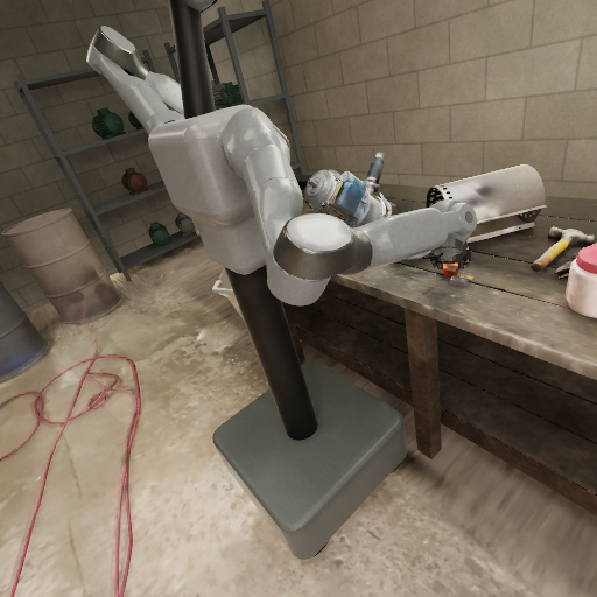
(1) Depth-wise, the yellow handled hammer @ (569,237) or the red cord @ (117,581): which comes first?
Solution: The yellow handled hammer
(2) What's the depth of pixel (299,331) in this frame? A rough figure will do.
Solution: 2.0 m
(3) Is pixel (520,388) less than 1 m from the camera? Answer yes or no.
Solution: No
